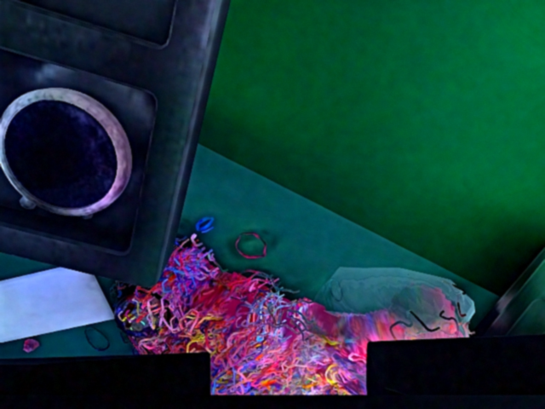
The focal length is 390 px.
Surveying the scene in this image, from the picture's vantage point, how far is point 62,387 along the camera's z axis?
36mm

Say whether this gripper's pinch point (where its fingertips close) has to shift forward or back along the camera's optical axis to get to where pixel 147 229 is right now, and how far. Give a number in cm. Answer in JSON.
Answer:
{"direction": "forward", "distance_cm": 3.9}

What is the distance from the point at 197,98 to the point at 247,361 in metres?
0.24

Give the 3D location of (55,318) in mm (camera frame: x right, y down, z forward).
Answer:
(-194, 102, 346)

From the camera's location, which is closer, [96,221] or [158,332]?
[96,221]

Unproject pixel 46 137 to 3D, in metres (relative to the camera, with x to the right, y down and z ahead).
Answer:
(-0.078, -0.023, 0.133)

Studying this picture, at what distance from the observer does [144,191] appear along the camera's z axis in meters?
0.14

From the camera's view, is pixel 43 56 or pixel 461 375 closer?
pixel 461 375

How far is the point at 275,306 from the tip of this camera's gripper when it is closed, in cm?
23.8

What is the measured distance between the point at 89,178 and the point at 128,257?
0.03m

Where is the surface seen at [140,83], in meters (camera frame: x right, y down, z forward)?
(-0.042, -0.038, 0.123)

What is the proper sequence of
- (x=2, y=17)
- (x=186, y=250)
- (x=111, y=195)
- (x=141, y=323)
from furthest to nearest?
(x=141, y=323) > (x=186, y=250) > (x=111, y=195) > (x=2, y=17)

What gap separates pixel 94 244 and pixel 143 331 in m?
0.23

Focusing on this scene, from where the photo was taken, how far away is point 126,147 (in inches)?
5.38

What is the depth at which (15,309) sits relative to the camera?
34.3 centimetres

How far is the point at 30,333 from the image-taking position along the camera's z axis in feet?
1.16

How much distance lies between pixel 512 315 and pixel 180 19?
31.9cm

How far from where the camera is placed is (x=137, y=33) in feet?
0.42

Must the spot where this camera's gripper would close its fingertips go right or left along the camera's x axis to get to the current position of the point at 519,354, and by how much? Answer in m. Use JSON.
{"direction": "right", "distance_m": 0.023}

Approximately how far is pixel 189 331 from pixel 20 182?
202 millimetres

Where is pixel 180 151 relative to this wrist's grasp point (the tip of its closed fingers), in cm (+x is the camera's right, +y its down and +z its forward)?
(-3.5, -6.2, 2.9)

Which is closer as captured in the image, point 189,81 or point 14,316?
point 189,81

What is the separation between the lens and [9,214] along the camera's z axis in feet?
0.48

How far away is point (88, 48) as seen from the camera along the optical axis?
12.0 centimetres

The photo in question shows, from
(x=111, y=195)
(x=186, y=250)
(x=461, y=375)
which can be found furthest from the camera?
(x=186, y=250)

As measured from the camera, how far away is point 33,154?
135 mm

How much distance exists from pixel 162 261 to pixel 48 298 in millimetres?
253
